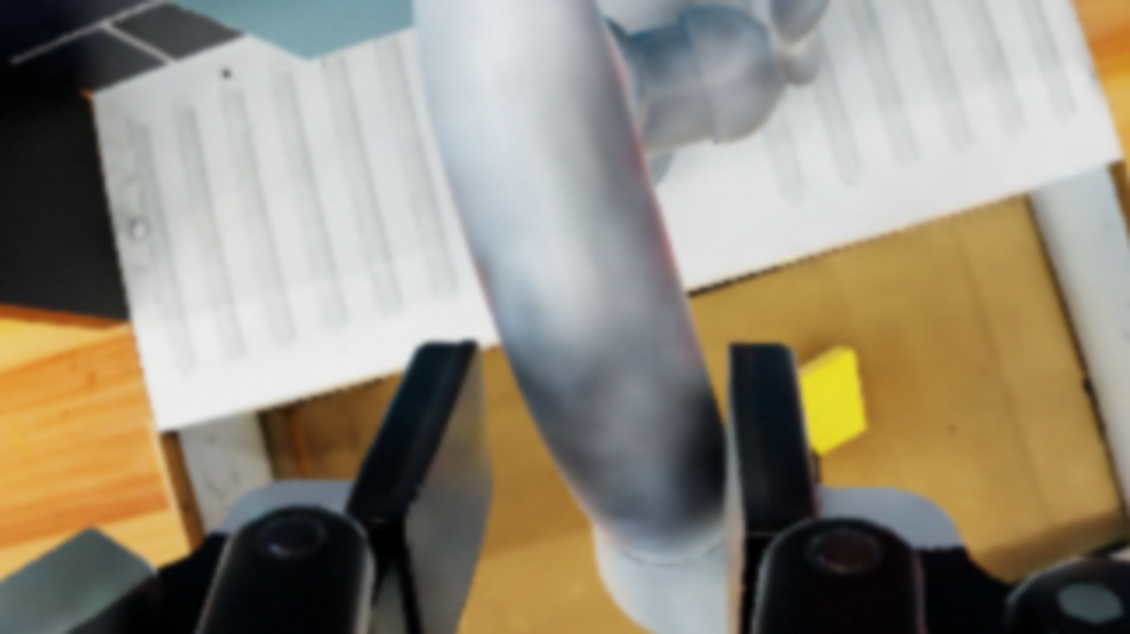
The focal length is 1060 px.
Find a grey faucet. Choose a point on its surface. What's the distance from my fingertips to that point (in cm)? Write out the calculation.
Where the fingertips would meet: pixel (607, 414), depth ≈ 12.2 cm
Grey faucet: pixel (519, 103), depth ≈ 9.8 cm
Ahead = object depth - fingertip depth = 9.8 - 12.2 = -2.4 cm
Right of the fingertips ≈ -0.6 cm
Down from the fingertips ≈ -3.3 cm
Total distance = sqrt(ahead^2 + right^2 + down^2) = sqrt((-2.4)^2 + (-0.6)^2 + (-3.3)^2) = 4.1 cm
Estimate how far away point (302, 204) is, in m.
0.318
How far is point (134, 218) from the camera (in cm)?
31.6
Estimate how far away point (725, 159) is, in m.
0.318
